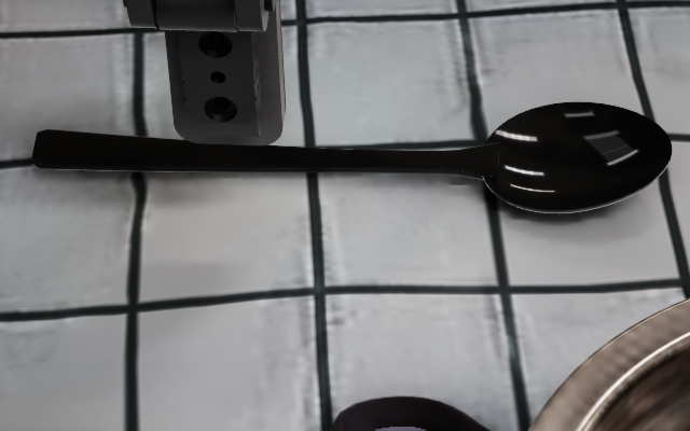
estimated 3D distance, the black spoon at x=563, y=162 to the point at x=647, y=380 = 111 mm
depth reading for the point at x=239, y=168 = 483 mm
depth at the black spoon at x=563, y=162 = 481 mm
